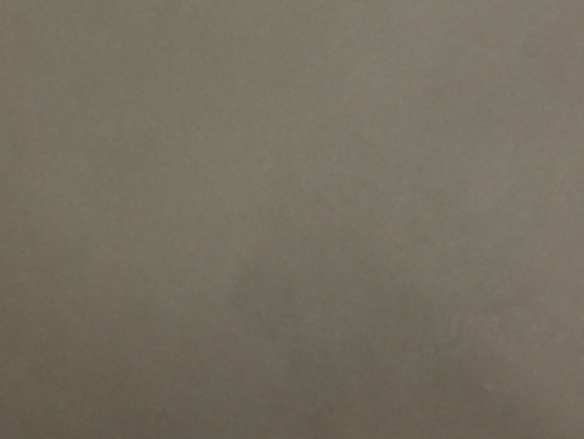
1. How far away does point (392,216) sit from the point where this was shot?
Around 27.8 cm.
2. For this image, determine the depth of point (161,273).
Around 28.0 cm.
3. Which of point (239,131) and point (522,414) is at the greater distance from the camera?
Point (522,414).
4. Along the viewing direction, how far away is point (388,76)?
Around 26.3 cm.
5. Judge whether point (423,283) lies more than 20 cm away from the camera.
Yes.
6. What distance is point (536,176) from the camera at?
Around 27.6 cm.
